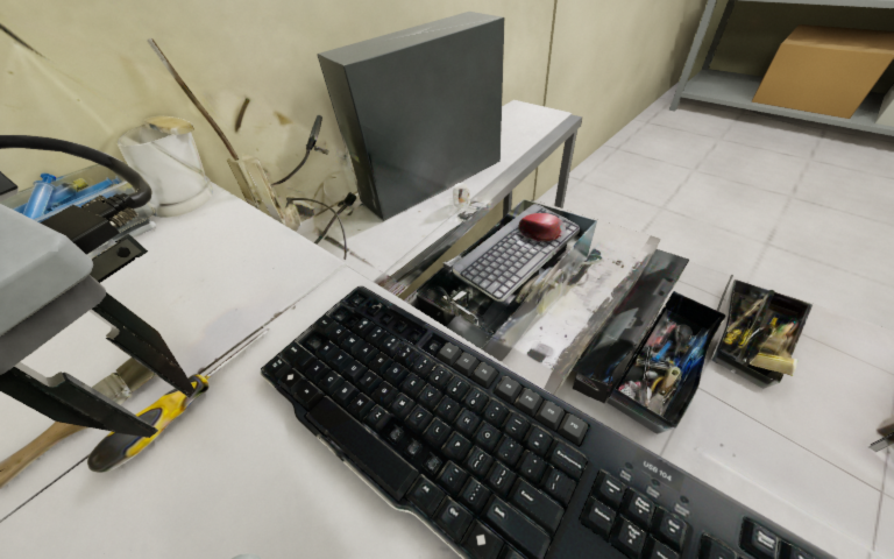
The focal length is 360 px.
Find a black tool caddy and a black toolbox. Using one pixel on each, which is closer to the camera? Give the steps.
Black tool caddy: pixel (746, 295), depth ≈ 120.3 cm
Black toolbox: pixel (640, 412), depth ≈ 91.6 cm
Comparison: 91.6 < 120.3
Closer to the camera: black toolbox
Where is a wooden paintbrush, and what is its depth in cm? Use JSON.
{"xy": [30, 452], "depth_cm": 30.8}
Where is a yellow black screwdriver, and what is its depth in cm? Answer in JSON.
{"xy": [97, 460], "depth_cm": 28.4}
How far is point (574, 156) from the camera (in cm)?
180.1
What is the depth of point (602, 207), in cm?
162.7
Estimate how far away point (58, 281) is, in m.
0.117
